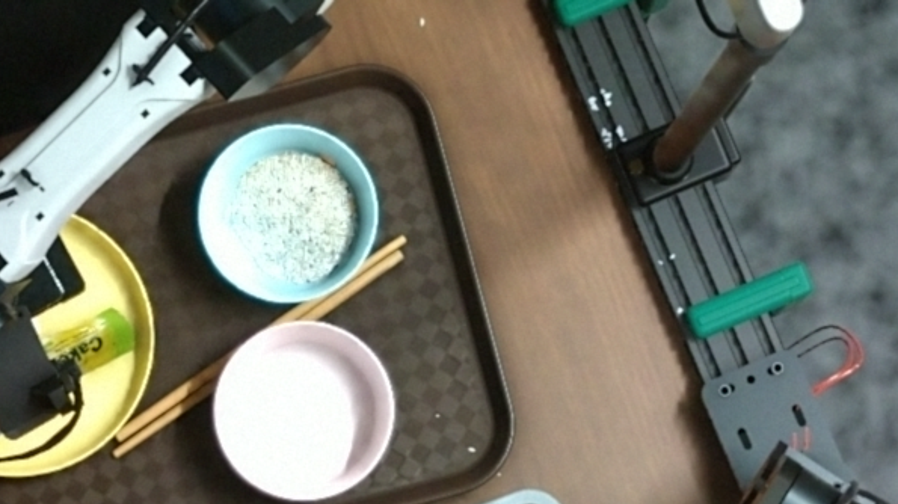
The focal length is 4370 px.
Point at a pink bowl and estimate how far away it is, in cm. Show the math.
Position in the image: (307, 424)
Opposite edges: (214, 410), (393, 410)
Size in the image = 393 − 214 = 179 px
Physical size ≈ 12.0 cm
Depth = focal length × physical size ÷ size in the image = 4370 × 12.0 ÷ 179 = 293.0 cm
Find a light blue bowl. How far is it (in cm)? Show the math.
Position in the image: (228, 252)
Opposite edges: (199, 213), (376, 213)
Size in the image = 376 − 199 = 177 px
Physical size ≈ 11.9 cm
Depth = focal length × physical size ÷ size in the image = 4370 × 11.9 ÷ 177 = 293.8 cm
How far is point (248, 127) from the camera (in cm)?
297.3
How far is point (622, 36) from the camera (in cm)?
296.5
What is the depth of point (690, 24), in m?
3.749
